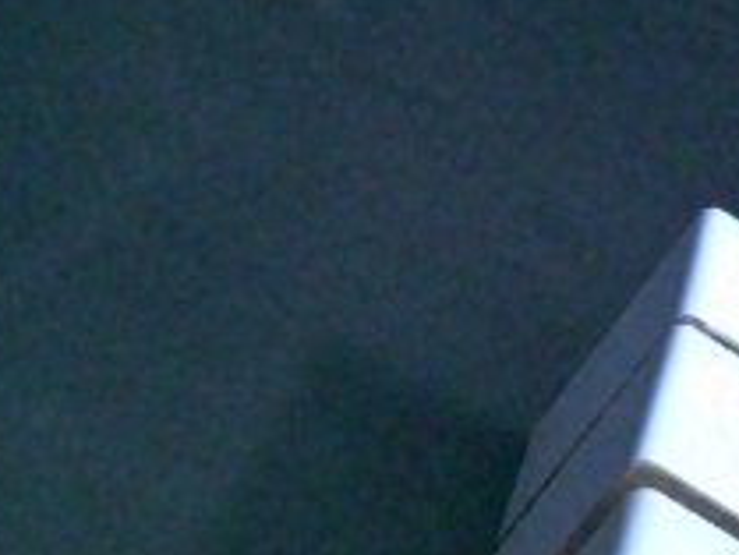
From where the picture was taken, point 609,401 is about 15 centimeters away.
The vector from point 609,401 to point 341,65 has a length of 8 centimeters.
From the lens, point 489,171 is about 22 centimeters away.
Point 489,171 and point 8,475 are 9 centimeters apart.
The camera sees point 712,30 at a depth of 29 centimeters.
